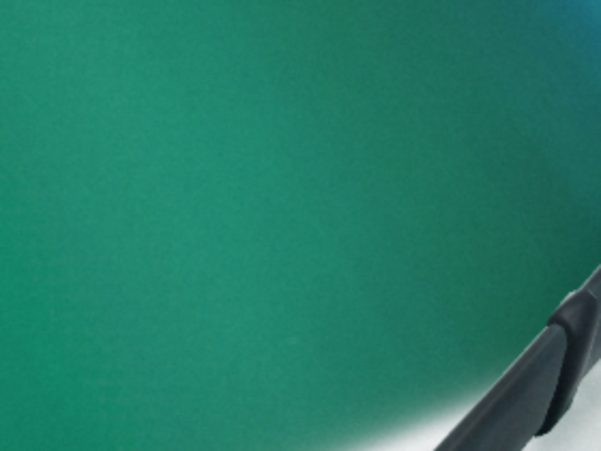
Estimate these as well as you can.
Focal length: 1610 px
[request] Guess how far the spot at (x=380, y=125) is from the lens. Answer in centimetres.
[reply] 23.2
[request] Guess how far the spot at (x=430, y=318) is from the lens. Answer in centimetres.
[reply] 21.4
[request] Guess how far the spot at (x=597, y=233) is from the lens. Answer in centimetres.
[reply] 22.4
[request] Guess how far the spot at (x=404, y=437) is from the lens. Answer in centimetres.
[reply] 20.4
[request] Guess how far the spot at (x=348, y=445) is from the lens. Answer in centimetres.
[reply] 20.3
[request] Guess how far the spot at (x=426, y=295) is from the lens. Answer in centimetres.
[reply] 21.6
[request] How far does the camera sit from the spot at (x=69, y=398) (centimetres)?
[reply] 20.3
